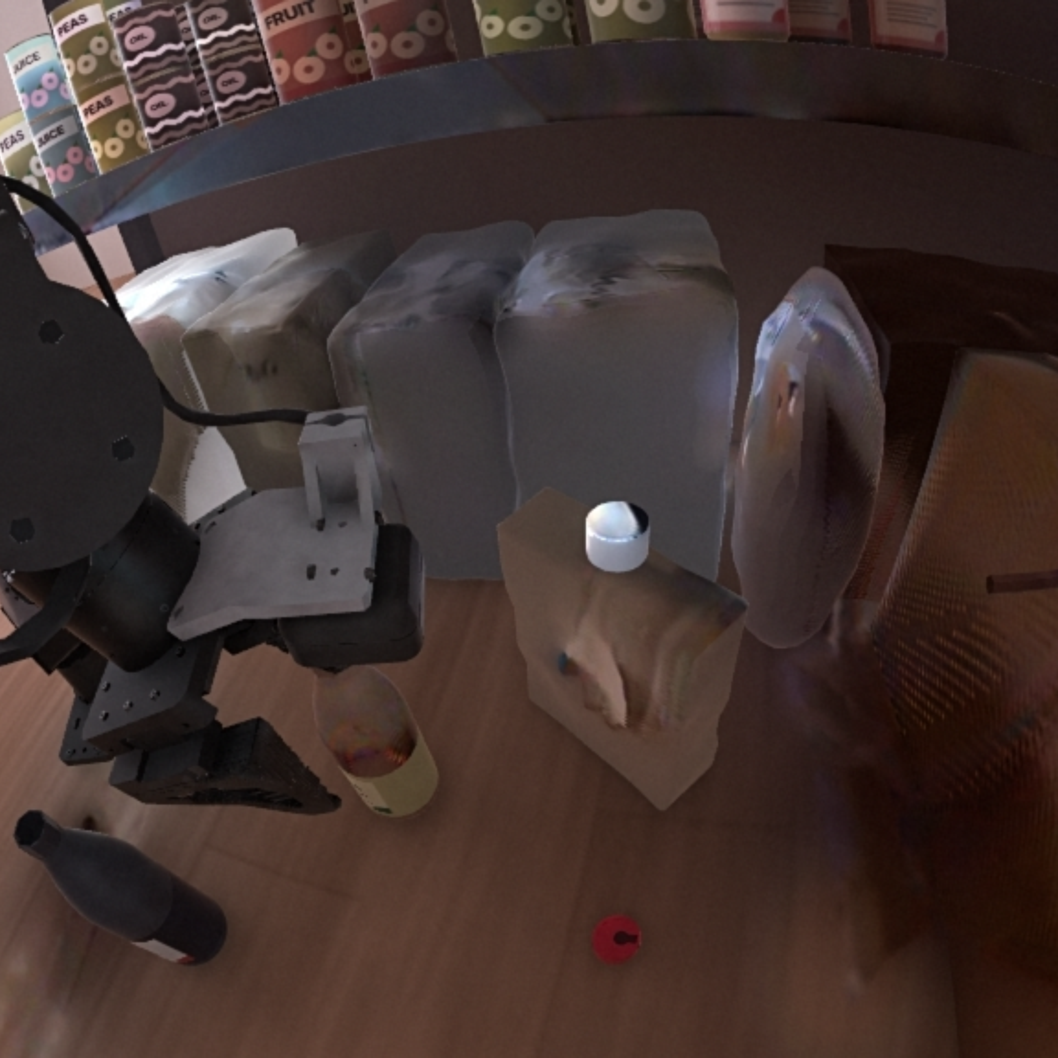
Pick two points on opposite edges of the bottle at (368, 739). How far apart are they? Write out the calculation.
True span: about 6.1 cm
Edge pixels: (332, 756), (415, 718)
Span in the image = sqrt((415 - 332)^2 + (756 - 718)^2) = 91 px
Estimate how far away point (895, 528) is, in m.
0.45
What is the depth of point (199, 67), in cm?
46.2
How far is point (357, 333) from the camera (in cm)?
48.6
